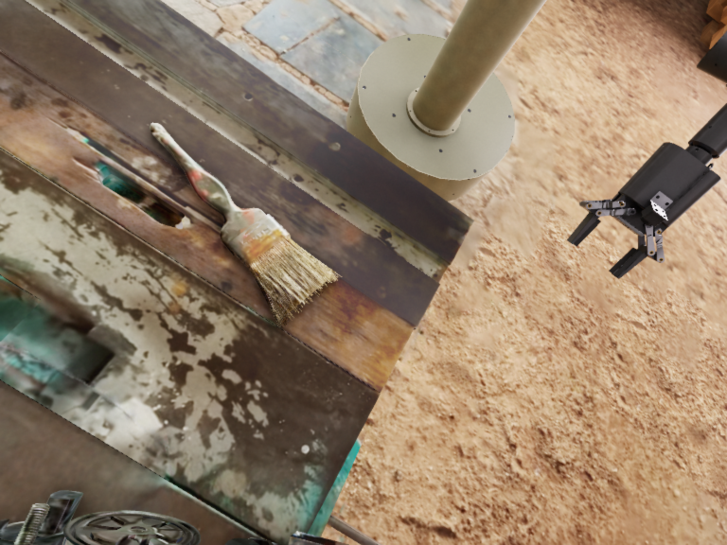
The z-distance from the camera to the paint brush near (261, 232) is 36 cm.
In camera coordinates, the point at (409, 141) has a depth of 120 cm.
Measured from the camera, the point at (478, 521) sits behind the point at (664, 219) by 69 cm.
Relative to the camera, the point at (627, 471) sits at a depth of 145 cm.
The depth at the point at (385, 104) is 122 cm.
The photo places the point at (621, 519) at a depth of 139 cm.
The distance of the point at (385, 104) from the paint brush near (261, 232) is about 101 cm.
Seen from the camera, the point at (180, 468) lies at a depth of 30 cm.
